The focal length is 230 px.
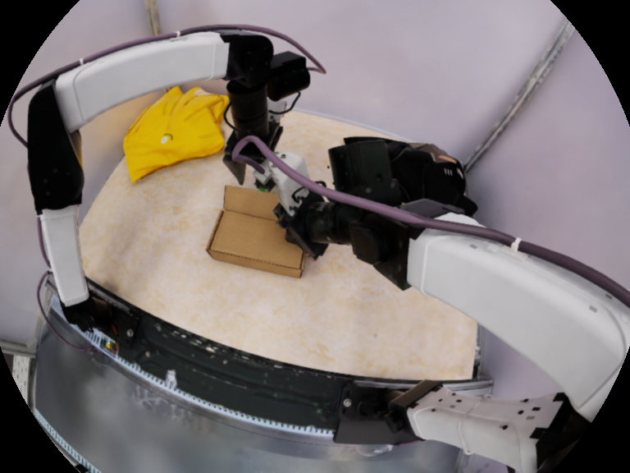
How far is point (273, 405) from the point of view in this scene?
1.094 ft

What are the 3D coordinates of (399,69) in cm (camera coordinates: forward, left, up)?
(50.7, -24.4, 47.9)

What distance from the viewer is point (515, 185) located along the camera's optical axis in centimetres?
47.3

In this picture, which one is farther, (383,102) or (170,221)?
(383,102)

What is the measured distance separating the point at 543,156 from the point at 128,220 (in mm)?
1082

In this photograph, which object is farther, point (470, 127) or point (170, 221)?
point (470, 127)

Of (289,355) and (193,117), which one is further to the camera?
(193,117)

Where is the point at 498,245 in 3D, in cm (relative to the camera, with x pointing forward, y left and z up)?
(10.9, -11.2, -0.6)

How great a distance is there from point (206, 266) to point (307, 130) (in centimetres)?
48.0

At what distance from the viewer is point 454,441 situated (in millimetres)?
140

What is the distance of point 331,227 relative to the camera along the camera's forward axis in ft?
0.912

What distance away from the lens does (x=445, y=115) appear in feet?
1.937

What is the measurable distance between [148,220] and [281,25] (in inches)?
24.90

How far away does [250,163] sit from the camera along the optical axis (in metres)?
0.221

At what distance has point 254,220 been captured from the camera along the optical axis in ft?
1.425

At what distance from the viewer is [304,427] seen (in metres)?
0.320

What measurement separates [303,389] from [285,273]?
22.5 cm
